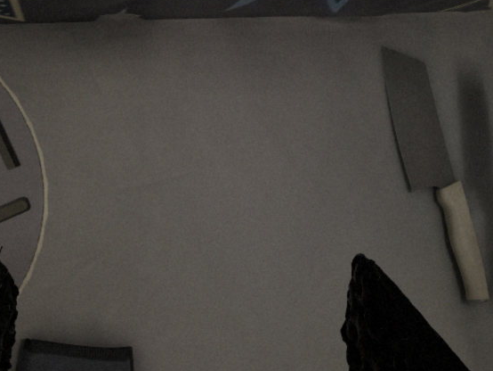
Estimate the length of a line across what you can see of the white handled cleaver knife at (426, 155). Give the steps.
True size ≈ 27.4 cm
Edge pixels: (394, 50), (471, 302)
Size in pixels = sqrt((471 - 394)^2 + (302 - 50)^2) = 264 px
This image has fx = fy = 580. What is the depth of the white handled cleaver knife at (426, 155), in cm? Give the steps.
Depth = focal length * true size / size in pixels = 580 * 27.4 / 264 = 60.2 cm
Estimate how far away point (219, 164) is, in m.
0.506
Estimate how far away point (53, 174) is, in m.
0.440
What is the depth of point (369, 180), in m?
0.580
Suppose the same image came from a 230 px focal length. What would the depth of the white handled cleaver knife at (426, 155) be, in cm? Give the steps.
Depth = focal length * true size / size in pixels = 230 * 27.4 / 264 = 23.9 cm
